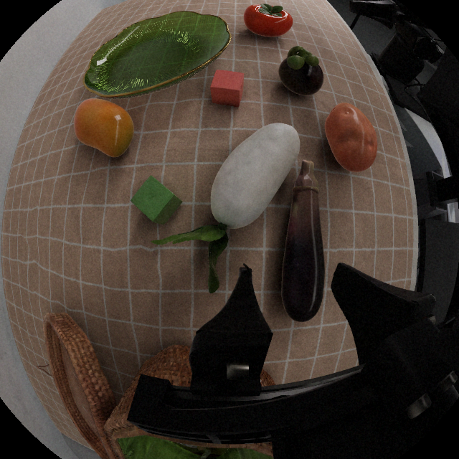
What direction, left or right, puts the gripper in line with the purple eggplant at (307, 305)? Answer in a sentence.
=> For alignment with the purple eggplant at (307, 305), the direction of travel is right.
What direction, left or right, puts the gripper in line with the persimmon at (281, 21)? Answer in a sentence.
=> For alignment with the persimmon at (281, 21), the direction of travel is right.
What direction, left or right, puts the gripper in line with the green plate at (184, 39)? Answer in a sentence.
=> For alignment with the green plate at (184, 39), the direction of travel is left.
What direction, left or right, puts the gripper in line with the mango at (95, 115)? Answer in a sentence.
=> For alignment with the mango at (95, 115), the direction of travel is left.
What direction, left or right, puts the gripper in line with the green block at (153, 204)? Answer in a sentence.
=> For alignment with the green block at (153, 204), the direction of travel is left.
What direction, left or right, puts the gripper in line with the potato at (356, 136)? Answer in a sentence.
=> For alignment with the potato at (356, 136), the direction of travel is right.
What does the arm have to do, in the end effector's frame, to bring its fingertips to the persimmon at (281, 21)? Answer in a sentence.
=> The fingertips will meet the persimmon at (281, 21) after a gripper-frame move of 4.4 cm right, 32.8 cm up and 18.7 cm forward.
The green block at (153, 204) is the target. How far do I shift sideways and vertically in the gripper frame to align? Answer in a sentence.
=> The in-plane displacement from the gripper axis to the green block at (153, 204) amounts to 11.4 cm left and 3.1 cm up.
